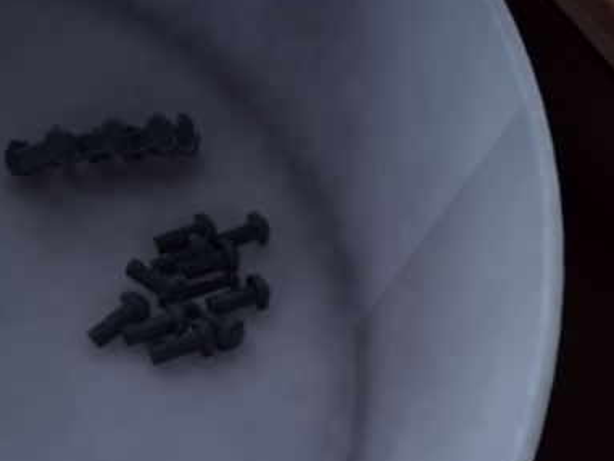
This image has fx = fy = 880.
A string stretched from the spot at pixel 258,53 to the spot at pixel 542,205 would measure 0.071 m.
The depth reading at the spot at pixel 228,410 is 0.118 m.
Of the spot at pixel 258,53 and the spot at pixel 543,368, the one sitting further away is the spot at pixel 258,53.
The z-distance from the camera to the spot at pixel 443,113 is 0.107 m.
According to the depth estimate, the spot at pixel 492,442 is 0.074 m from the camera.
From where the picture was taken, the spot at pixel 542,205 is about 0.084 m away.
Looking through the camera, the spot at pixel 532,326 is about 0.077 m away.
